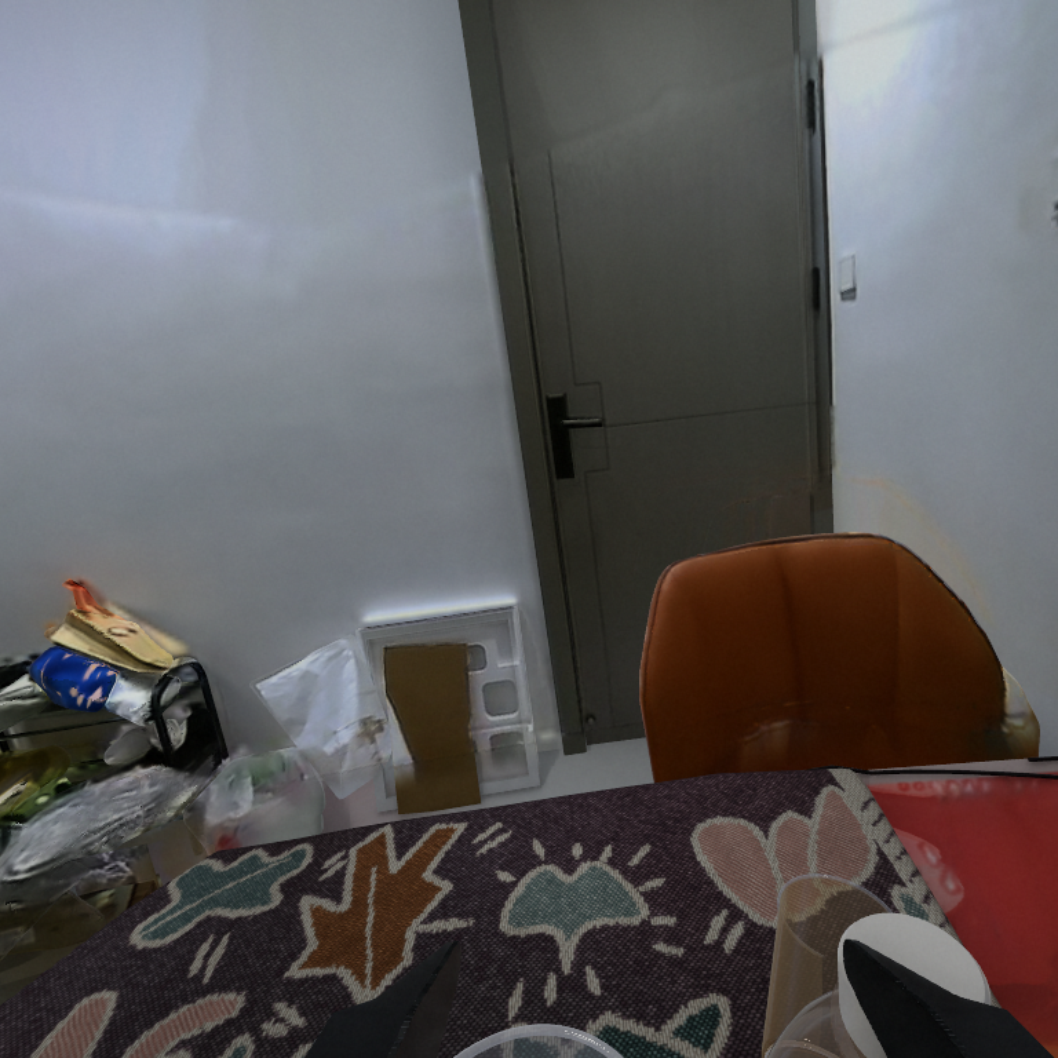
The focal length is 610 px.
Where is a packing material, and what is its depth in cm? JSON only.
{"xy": [436, 739], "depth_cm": 165.4}
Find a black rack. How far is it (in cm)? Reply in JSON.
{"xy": [186, 761], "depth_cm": 156.4}
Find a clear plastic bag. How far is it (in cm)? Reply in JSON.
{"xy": [0, 905], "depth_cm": 96.4}
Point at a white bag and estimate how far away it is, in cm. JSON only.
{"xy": [336, 685], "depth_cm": 154.2}
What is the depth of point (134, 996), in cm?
41.7
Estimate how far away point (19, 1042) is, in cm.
39.4
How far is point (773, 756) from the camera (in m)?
0.78
